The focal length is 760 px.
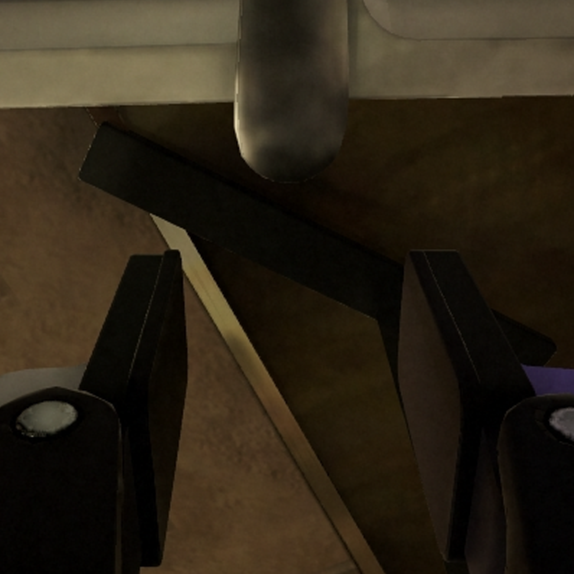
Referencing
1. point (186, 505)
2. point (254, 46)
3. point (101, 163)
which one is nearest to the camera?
point (254, 46)

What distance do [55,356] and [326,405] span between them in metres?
0.389

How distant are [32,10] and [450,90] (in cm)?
8.5

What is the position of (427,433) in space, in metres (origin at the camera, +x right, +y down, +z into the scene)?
(0.016, 0.017, 0.089)

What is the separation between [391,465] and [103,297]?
0.496 metres

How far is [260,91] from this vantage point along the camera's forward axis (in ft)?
0.403

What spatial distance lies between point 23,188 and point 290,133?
87.7 centimetres

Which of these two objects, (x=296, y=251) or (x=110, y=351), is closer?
(x=110, y=351)

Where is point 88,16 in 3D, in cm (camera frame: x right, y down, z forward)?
(-3.8, -5.2, 14.3)

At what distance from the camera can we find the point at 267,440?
3.659ft

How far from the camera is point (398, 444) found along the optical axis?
3.714 ft

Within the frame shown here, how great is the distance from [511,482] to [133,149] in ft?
2.903

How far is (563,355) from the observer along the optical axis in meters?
1.069

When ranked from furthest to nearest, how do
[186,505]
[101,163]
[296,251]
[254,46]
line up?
[186,505] > [296,251] > [101,163] > [254,46]

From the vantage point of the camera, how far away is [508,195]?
0.961m

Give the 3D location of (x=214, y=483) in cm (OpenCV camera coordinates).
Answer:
(-11.0, 29.6, 114.9)

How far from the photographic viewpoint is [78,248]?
973 mm

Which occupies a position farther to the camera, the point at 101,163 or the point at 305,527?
the point at 305,527

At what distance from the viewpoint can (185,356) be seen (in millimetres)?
108

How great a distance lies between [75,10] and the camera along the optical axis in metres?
0.148

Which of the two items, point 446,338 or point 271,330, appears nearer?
point 446,338

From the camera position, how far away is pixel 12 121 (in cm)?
89.7
